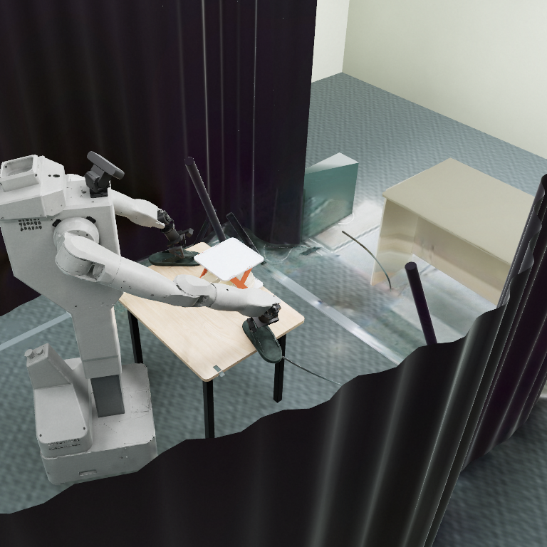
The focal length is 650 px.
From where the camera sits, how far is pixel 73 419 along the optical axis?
282.2 cm

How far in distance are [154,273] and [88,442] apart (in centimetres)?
97.8

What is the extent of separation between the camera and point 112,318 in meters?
2.637

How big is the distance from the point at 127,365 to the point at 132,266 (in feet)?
3.663

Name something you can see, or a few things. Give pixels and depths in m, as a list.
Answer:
- white shoe rack [231,258]: 3.132 m

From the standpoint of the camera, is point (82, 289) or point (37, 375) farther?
point (37, 375)

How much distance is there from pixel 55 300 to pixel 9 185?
0.506m

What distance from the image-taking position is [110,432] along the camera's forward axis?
295.2 centimetres

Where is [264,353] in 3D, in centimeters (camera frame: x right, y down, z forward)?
(-3.9, 35.1, 285.0)

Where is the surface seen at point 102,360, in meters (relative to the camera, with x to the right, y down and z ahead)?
(-0.726, 0.371, 2.770)

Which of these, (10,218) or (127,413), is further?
(127,413)

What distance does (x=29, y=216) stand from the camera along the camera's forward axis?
2206 millimetres

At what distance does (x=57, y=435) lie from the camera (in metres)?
2.791

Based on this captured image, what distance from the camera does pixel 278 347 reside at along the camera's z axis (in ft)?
9.447

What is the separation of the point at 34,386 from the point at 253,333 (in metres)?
0.974

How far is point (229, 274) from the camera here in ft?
9.958

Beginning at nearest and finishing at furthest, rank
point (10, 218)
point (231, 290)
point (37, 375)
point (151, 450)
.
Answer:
point (10, 218), point (231, 290), point (37, 375), point (151, 450)

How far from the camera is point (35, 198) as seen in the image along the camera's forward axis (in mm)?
2166
